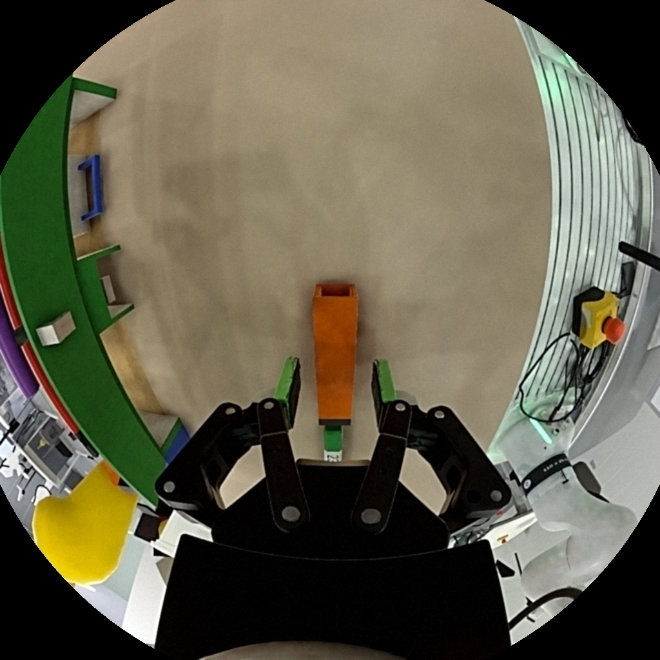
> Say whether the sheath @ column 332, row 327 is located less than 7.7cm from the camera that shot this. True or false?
false
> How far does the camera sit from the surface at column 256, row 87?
Close to 9.3cm.
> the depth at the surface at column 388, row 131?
Its depth is about 10.7cm.
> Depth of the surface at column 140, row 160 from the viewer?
Maybe 10.9cm.
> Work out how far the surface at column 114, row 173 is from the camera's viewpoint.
That's 11.0cm.
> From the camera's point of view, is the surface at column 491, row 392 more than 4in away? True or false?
true
